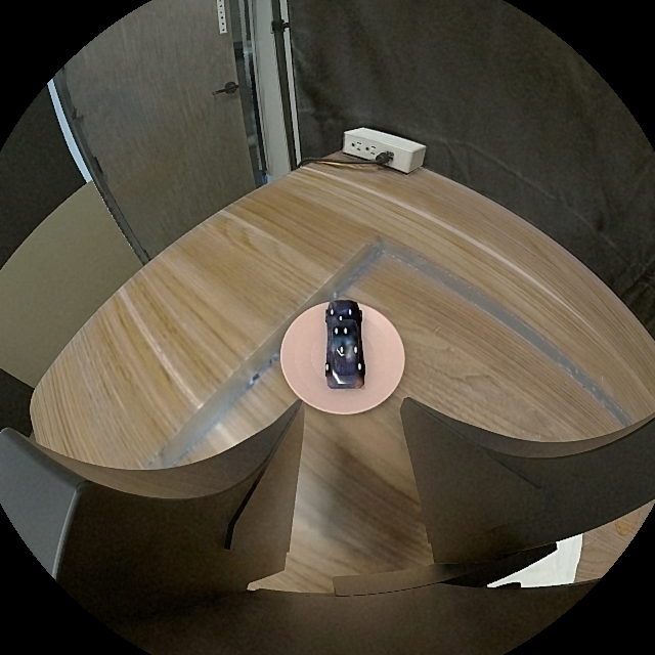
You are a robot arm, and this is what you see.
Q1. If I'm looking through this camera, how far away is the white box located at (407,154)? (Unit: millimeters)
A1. 341

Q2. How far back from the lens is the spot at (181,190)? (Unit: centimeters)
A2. 121.7

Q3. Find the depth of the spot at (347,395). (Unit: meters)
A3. 0.182

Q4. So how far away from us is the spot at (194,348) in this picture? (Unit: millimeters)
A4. 206

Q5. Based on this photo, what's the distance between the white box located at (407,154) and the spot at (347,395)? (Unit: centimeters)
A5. 38.9

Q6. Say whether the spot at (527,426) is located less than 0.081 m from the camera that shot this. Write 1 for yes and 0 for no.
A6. 0

